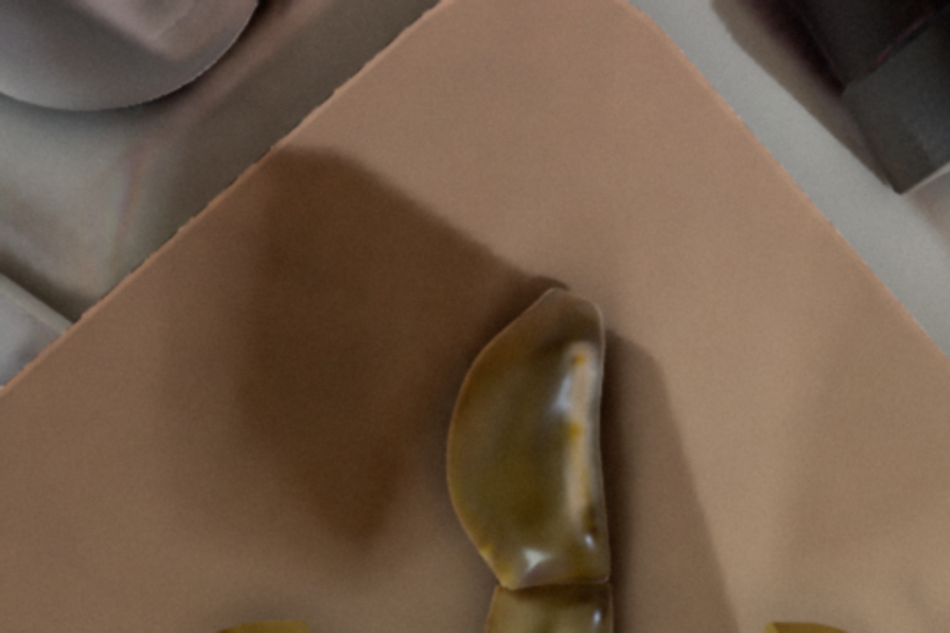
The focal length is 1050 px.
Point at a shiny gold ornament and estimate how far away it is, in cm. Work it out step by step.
Pixel: (548, 568)
Edges: (447, 464), (601, 460)
Apparent span = √((601 - 447)² + (464 - 460)²) = 154 px
Physical span ≈ 1.5 cm
Distance from the camera = focal length · physical span / apparent span = 1050 · 1.5 / 154 = 10.2 cm
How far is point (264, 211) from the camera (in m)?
0.102
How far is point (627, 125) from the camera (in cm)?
10.3
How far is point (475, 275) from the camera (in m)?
0.103
